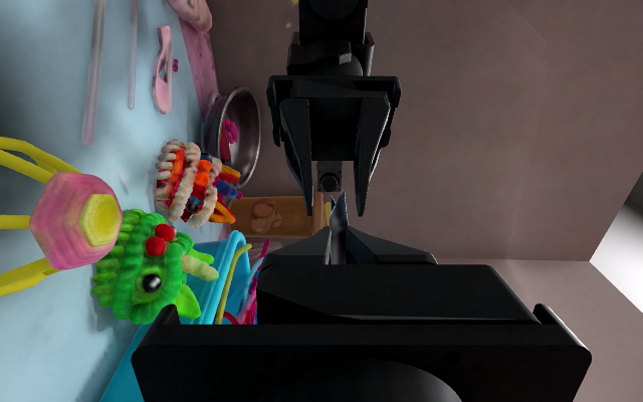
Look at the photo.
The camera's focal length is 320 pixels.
Is point <477, 348> nearer to the point the photo was taken from than the translucent glue stick at pixel <134, 19>? Return JSON. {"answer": true}
how far away is point <543, 371> from the camera in this shot
Report lengths in inches. Return JSON. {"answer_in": 2.8}
Does point <237, 347> fall at a range of less than 2.1 in from the camera? Return JSON. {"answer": false}
What's the z-distance of point <334, 19> from the camera, in inches? Return JSON. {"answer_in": 10.4}
How far is it from the translucent glue stick at pixel <134, 19> over to point <334, 19>, in inches? Return JSON. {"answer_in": 6.7}
what is distance of point <121, 240> to the camera
Report lengths in inches. Return JSON. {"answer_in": 9.5}
What's farther from the viewpoint: point <316, 105> or point <350, 327>? Return JSON. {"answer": "point <316, 105>"}
